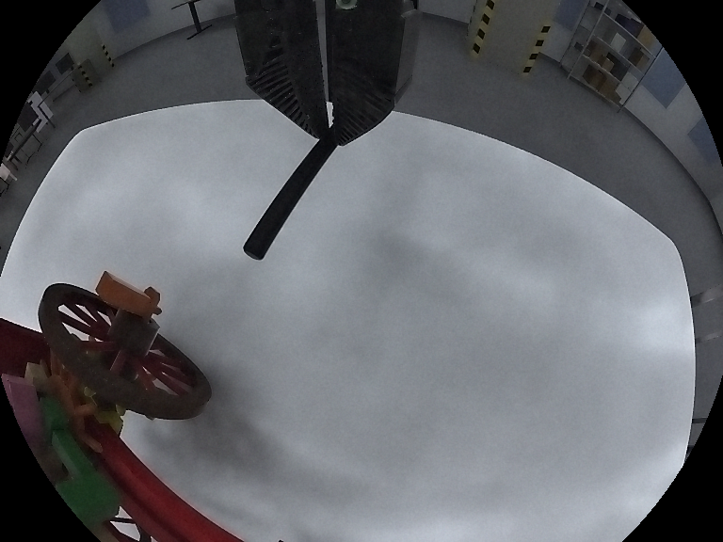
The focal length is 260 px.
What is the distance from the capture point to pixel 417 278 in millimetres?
158

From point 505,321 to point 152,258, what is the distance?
0.851 feet

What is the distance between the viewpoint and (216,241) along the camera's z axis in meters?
0.162

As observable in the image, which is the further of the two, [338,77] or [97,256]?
[97,256]

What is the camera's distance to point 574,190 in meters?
0.203

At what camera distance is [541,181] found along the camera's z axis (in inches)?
7.93

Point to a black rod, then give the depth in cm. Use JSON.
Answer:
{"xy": [268, 232], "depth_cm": 9.8}

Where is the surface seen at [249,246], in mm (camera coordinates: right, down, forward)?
(-43, -10, 94)

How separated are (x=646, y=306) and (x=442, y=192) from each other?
269 mm

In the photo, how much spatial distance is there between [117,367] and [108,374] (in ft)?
0.043

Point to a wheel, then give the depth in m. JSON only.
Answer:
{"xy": [105, 363], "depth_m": 0.071}

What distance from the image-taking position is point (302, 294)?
0.151 metres

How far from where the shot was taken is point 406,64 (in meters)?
0.075

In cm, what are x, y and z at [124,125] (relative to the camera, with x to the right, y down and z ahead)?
(-36.1, -22.2, 23.1)

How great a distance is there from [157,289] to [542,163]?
37.0cm

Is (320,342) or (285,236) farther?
(285,236)

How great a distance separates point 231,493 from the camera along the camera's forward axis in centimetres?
10.2

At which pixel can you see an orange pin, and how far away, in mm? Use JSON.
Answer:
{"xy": [125, 294], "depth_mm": 75}

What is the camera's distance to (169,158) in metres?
0.195
